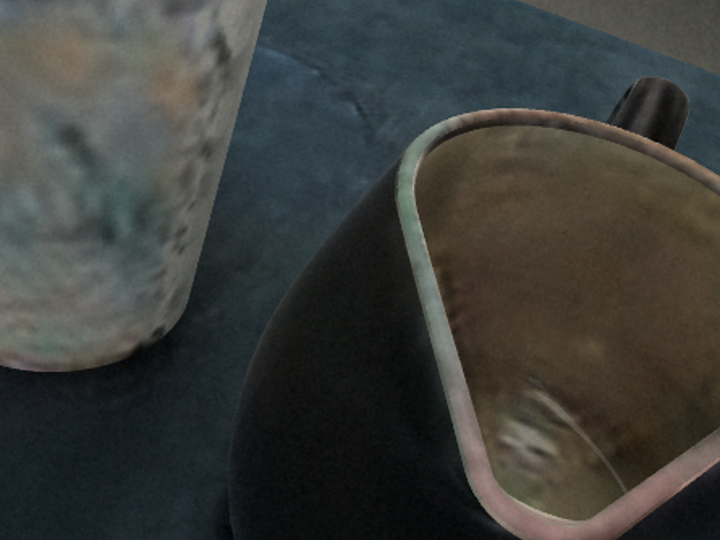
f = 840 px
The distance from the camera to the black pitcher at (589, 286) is 16.3 centimeters.
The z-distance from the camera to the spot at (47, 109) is 11.9 centimeters.
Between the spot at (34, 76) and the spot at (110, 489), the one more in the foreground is the spot at (34, 76).
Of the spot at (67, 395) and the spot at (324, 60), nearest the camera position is the spot at (67, 395).
